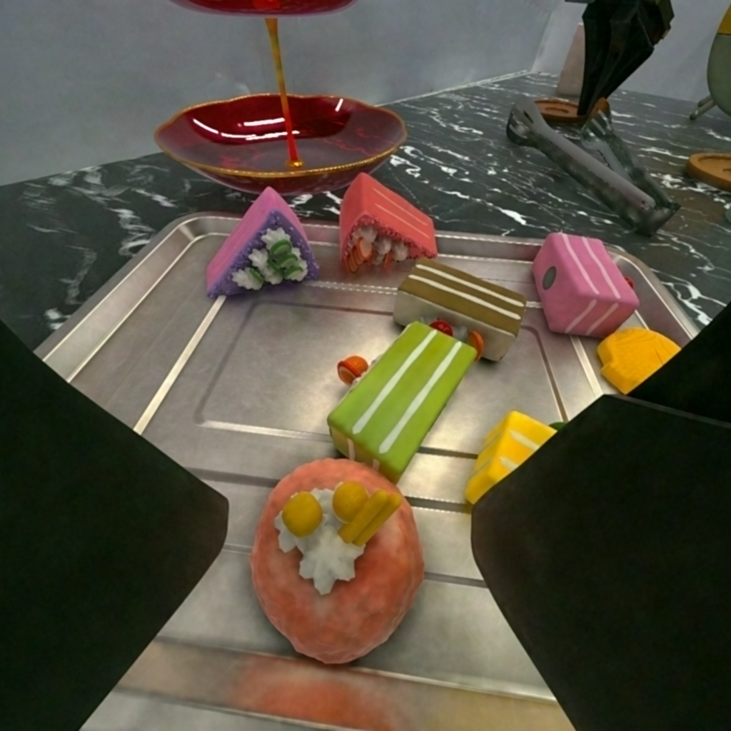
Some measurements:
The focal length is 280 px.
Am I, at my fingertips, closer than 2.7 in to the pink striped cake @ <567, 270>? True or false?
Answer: false
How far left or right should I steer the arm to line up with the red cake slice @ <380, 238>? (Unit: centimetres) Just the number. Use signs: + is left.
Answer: -1.2
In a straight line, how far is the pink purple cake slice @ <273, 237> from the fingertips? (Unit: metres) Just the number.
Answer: 0.141
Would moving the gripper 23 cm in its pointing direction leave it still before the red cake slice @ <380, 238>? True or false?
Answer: false
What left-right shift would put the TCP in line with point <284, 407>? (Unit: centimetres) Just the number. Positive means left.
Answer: 3.6
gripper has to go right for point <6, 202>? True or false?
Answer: false
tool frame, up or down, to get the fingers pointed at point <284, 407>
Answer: up
